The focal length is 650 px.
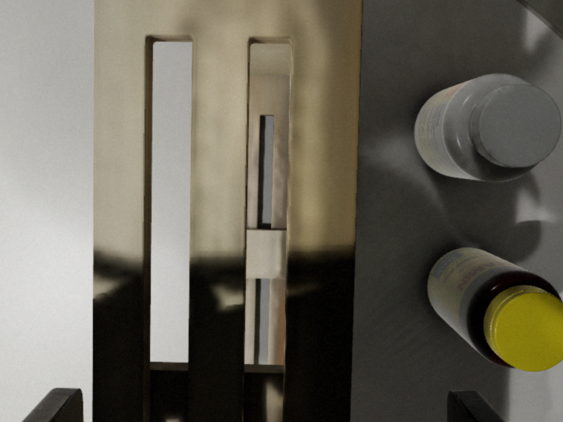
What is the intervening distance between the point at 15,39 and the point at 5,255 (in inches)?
5.45

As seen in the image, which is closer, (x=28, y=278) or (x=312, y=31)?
(x=312, y=31)

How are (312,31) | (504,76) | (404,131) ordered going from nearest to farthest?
(312,31) < (504,76) < (404,131)

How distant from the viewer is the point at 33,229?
0.416m

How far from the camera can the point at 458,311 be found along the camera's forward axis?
0.352 metres

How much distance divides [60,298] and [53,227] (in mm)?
46

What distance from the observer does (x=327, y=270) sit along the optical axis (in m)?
0.134

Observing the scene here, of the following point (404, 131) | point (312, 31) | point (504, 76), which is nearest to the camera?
point (312, 31)

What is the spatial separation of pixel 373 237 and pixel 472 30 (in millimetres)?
145

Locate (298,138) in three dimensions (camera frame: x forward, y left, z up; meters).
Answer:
(0.131, -0.003, 0.015)

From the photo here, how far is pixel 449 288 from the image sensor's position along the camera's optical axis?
37.4 centimetres

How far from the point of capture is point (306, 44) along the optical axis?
0.129 m

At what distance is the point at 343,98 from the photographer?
0.130 m

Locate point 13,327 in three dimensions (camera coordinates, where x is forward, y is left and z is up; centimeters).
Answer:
(42.2, 17.4, -7.6)

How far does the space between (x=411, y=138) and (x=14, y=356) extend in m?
0.294

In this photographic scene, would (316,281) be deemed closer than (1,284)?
Yes

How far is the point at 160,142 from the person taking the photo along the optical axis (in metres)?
0.413

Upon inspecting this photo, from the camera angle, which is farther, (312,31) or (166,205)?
(166,205)

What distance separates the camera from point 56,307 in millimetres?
421

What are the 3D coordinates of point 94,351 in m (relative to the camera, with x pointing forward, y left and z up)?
(0.135, 0.039, -0.029)

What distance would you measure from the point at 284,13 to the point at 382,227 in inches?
11.95

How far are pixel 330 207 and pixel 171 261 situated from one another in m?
0.301

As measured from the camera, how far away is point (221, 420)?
0.136m
